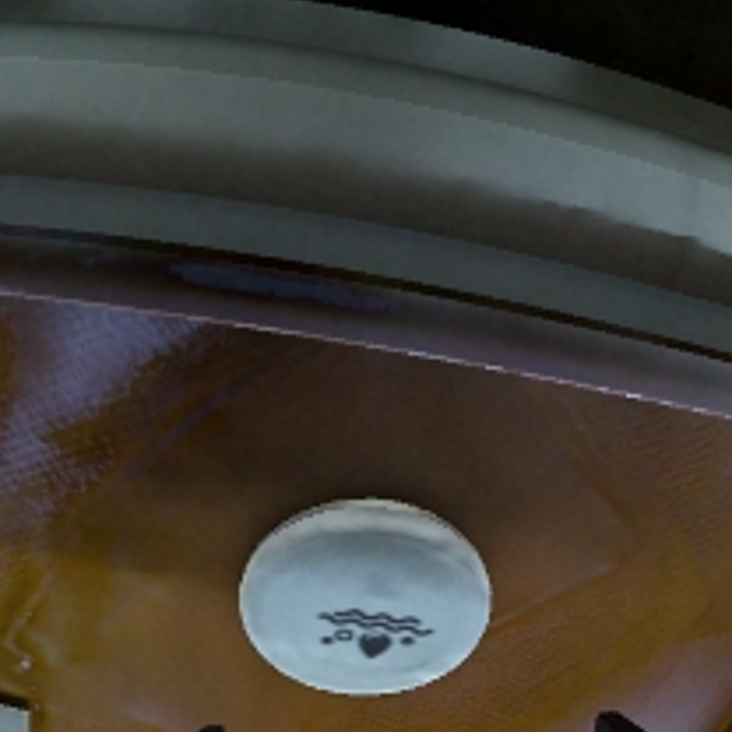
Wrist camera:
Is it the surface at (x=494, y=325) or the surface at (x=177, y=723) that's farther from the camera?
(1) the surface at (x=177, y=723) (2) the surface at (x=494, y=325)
1
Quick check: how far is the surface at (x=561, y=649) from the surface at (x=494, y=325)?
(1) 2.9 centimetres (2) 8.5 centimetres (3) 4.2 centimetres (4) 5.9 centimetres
2
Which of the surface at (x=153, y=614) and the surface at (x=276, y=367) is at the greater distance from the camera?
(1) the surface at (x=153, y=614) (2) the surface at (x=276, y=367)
1
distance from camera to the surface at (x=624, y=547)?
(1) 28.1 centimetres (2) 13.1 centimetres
2
